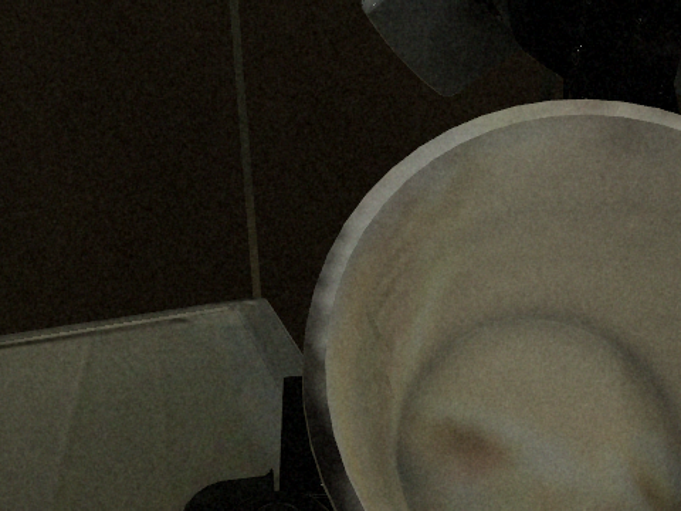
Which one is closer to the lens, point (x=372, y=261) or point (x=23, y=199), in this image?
point (x=372, y=261)
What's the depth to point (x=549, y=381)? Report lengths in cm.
around 16.3 cm
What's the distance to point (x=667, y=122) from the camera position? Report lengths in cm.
around 13.0 cm
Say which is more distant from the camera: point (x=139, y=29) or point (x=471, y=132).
point (x=139, y=29)
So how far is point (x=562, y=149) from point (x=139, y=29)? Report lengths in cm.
around 125.9 cm
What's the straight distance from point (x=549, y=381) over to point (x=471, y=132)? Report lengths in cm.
around 5.0 cm
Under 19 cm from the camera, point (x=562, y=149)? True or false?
true
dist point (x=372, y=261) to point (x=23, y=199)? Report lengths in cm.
around 128.8 cm
